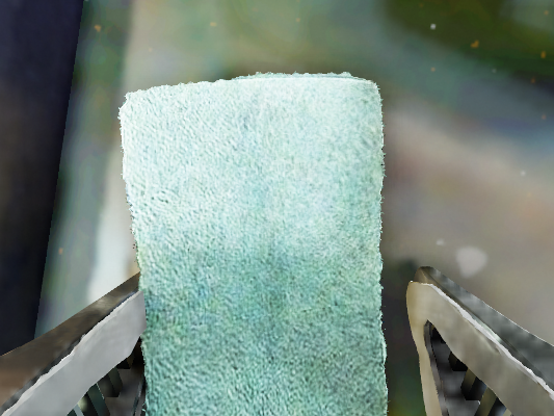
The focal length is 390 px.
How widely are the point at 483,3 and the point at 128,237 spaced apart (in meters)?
0.115

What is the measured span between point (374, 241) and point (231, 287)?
0.104ft

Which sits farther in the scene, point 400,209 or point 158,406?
point 400,209

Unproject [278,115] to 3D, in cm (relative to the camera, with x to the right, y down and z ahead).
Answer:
(0.0, -1.9, 8.1)

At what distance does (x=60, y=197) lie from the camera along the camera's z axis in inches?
4.37

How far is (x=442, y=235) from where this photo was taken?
101 mm

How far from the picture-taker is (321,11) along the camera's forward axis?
10.5 cm

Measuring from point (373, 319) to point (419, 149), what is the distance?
4.8 centimetres

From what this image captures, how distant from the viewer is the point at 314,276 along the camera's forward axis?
0.264ft

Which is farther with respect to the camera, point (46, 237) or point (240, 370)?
point (46, 237)

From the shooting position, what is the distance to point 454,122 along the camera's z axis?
101 mm

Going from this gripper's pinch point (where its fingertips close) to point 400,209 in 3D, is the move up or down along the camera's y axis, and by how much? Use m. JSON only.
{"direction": "up", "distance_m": 0.019}

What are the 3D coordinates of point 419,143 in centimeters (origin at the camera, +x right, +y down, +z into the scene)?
(3.8, -1.7, 10.2)

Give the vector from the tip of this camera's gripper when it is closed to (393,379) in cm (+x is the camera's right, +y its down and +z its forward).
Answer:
(2.8, 2.6, 0.3)

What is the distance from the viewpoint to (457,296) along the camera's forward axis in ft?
0.247

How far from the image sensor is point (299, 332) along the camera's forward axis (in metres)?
0.082

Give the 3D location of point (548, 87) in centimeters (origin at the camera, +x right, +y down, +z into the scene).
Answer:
(7.1, -3.1, 9.9)

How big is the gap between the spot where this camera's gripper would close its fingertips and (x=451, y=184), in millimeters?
50

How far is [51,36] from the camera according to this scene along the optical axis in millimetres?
102

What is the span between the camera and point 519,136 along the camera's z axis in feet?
0.326

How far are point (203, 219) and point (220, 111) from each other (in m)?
0.023

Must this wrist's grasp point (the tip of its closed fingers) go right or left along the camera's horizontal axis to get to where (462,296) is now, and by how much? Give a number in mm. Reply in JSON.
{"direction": "right", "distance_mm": 33}

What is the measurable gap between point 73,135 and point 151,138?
0.044 metres

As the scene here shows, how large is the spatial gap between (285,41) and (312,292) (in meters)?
0.068

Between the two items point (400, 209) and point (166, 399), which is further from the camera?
point (400, 209)
